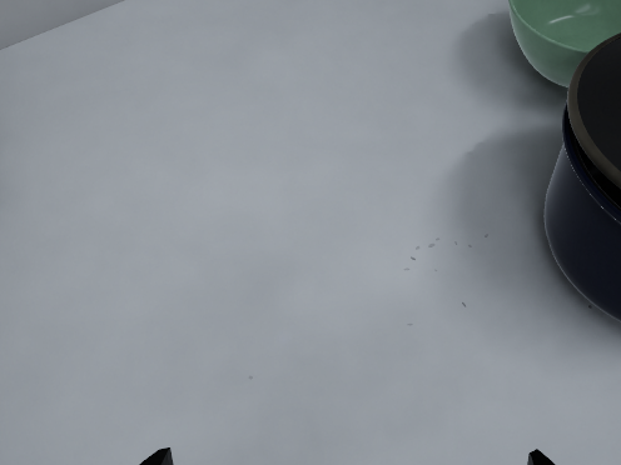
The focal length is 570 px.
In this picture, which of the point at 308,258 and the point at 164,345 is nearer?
the point at 164,345

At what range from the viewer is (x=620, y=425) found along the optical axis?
0.899 ft

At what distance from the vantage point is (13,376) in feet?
1.085

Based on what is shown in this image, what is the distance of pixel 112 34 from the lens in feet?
1.705

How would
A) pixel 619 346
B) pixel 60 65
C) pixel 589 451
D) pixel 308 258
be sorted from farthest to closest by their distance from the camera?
pixel 60 65 > pixel 308 258 > pixel 619 346 > pixel 589 451

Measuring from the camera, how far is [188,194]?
399 millimetres

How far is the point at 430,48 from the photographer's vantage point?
469 mm

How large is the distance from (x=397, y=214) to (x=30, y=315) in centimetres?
23.3

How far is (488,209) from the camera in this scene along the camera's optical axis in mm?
365

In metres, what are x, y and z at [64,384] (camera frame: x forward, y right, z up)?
(0.324, -0.135, -0.085)

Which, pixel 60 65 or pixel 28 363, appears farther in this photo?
pixel 60 65

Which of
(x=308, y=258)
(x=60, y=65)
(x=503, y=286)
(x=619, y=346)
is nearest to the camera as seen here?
(x=619, y=346)

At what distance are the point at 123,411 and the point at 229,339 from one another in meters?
0.067

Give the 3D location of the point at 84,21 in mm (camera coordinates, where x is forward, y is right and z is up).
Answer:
(535, -199, 187)

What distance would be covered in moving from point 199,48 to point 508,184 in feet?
0.936

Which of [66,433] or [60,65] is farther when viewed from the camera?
[60,65]

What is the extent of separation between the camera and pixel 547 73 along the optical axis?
404mm

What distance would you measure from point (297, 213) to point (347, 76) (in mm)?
141

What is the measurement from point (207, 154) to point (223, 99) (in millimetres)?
59

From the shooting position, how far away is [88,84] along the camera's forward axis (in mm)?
481

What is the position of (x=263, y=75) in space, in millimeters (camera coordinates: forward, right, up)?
(467, -37, 126)

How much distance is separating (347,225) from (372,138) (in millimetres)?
81

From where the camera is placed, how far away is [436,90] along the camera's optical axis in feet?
1.436
